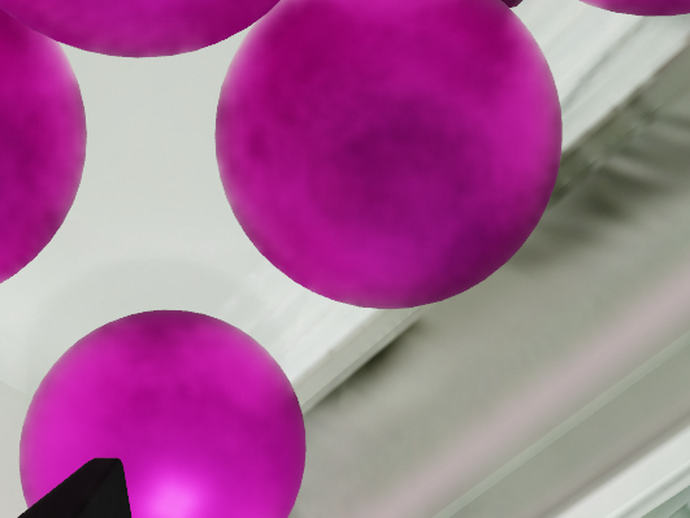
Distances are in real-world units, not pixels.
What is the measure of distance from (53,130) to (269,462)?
0.234 feet

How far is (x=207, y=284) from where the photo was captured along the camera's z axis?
0.644 ft

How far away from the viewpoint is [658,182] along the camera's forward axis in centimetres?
16.8

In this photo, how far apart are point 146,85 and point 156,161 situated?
0.052 feet

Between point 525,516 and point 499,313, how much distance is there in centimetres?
4.2

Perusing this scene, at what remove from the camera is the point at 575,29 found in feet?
0.564

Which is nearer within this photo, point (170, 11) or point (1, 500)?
point (170, 11)

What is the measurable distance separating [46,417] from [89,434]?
12 millimetres

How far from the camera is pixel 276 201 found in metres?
0.130

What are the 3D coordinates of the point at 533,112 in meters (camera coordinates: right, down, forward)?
(0.027, -0.021, 0.130)

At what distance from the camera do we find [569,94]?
0.590ft

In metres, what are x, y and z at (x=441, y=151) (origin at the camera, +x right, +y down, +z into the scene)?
(0.013, -0.014, 0.123)

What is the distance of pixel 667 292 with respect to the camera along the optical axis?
0.511 feet

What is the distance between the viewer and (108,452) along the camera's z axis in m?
0.157

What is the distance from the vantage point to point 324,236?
0.424 ft

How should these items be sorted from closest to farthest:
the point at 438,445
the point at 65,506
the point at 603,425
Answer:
the point at 65,506 < the point at 603,425 < the point at 438,445

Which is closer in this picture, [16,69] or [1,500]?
[16,69]

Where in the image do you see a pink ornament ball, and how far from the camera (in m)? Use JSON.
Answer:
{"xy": [389, 183], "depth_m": 0.123}
